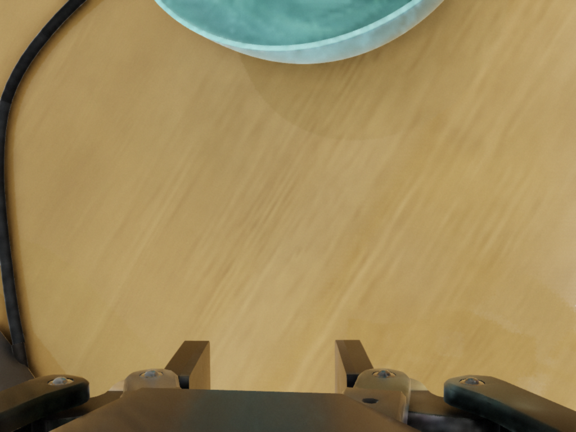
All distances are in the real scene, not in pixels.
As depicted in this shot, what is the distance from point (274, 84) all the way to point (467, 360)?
16.4cm

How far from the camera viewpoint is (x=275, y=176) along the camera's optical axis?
301 millimetres

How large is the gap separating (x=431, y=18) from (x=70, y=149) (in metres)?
0.211

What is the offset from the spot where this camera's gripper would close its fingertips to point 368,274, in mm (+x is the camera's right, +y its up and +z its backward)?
(42, 21, -99)

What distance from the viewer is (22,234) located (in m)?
0.345

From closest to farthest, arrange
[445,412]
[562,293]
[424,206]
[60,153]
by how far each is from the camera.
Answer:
1. [445,412]
2. [562,293]
3. [424,206]
4. [60,153]

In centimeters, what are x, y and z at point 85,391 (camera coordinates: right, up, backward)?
(-4.3, -3.7, -12.7)

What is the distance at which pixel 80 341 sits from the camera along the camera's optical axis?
12.73 inches

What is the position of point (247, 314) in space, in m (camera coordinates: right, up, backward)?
(-0.020, -0.049, -0.295)

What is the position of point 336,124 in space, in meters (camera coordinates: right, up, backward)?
(0.024, 0.045, -0.294)

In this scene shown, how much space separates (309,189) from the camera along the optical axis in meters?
0.294

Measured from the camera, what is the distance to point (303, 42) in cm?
29.2

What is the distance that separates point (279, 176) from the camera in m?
0.300

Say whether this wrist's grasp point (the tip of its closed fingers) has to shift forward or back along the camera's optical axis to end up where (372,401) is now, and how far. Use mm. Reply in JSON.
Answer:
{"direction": "back", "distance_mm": 74}

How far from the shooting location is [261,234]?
29.9cm

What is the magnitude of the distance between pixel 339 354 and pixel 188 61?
0.709 feet

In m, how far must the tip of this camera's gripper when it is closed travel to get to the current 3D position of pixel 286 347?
0.108

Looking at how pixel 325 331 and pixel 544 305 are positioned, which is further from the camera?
pixel 325 331

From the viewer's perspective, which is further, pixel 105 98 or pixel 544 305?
pixel 105 98

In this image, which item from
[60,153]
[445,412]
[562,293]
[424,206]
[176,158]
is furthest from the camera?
[60,153]

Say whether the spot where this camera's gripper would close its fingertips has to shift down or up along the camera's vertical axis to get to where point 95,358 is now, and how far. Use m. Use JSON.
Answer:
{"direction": "down", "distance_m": 0.029}

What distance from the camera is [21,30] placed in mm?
366

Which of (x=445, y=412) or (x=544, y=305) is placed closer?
(x=445, y=412)

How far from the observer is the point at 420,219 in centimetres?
27.5

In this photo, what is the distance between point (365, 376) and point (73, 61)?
291mm

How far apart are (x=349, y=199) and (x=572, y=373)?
12.2 centimetres

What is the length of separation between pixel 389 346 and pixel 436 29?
0.500ft
